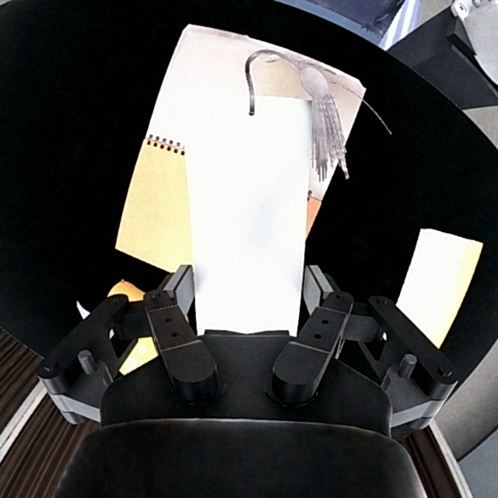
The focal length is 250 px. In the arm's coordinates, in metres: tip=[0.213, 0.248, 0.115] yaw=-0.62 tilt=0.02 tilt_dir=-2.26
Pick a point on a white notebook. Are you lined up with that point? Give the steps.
White notebook: pixel (440, 296)
Where the gripper would land: (250, 226)
Gap right in the picture ≈ 0.301 m
Gap up in the picture ≈ -0.103 m
Picture right, in the arm's axes = (cos(yaw), sin(yaw)) = (cos(-0.62), sin(-0.62)) = (0.814, -0.581)
Picture up, in the arm's axes = (-sin(yaw), cos(yaw)) = (0.581, 0.814)
Move = gap right × picture right + gap up × picture up = 0.301 × (0.814, -0.581) + (-0.103) × (0.581, 0.814) = (0.185, -0.259) m
Goal = tip + move = (0.213, 0.248) + (0.185, -0.259) = (0.398, -0.011) m
Distance to move = √(0.185² + (-0.259)²) = 0.318 m
Lined up (within 0.02 m)? 0.318 ≥ 0.02, so no
